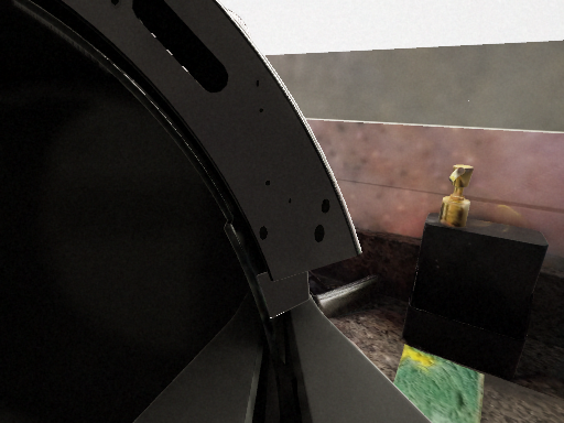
Could you estimate how far the black soap dispenser caddy at pixel (463, 255) is from the camera? 34.8cm
Could you estimate how far the surface at (443, 249) is from the camera? 35.7cm
Could you estimate how far the surface at (20, 169) is from the camera? 16.9cm
Could you estimate how far the surface at (41, 30) is from the camera? 10.4cm
Could you estimate how far the surface at (353, 97) is from the camera? 47.2cm
Could you estimate how far the surface at (134, 64) is from the camera? 6.3cm
The surface at (353, 288) is how far from the camera? 41.8cm
